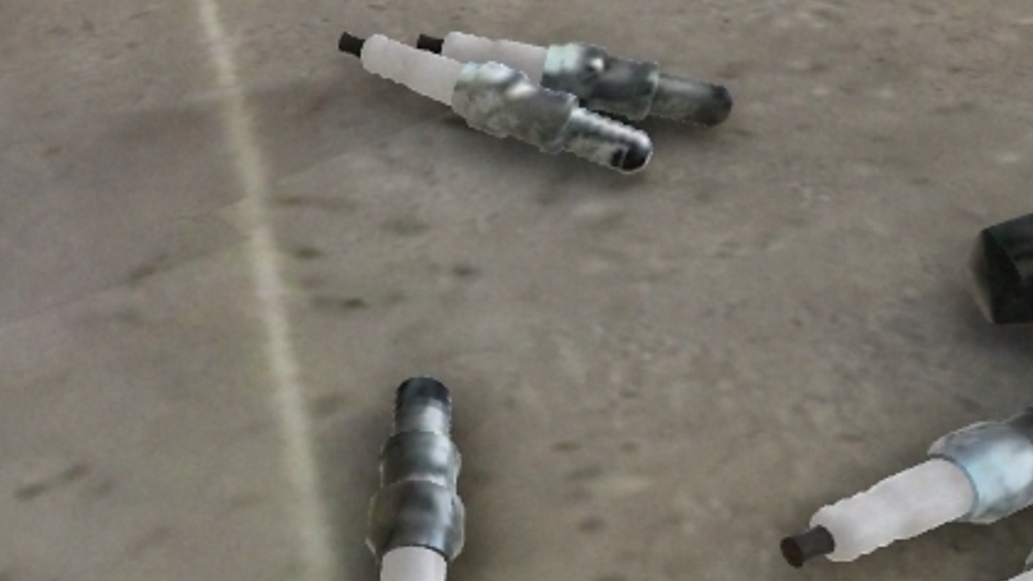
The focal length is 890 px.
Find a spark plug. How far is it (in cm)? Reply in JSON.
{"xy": [420, 523], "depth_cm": 15.0}
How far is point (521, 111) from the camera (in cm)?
22.5
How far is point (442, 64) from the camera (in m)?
0.23
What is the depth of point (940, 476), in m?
0.16
